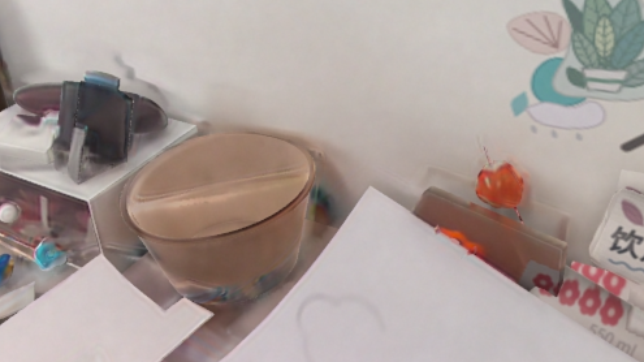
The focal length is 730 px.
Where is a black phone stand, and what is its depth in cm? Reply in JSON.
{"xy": [81, 119], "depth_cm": 66.1}
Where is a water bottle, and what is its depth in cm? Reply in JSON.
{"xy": [616, 328], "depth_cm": 52.0}
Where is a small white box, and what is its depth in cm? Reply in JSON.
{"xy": [24, 133], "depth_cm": 70.7}
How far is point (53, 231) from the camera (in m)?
0.686
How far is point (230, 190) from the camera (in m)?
0.734
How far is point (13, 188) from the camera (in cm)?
68.7
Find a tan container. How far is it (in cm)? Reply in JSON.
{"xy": [216, 244], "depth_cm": 58.1}
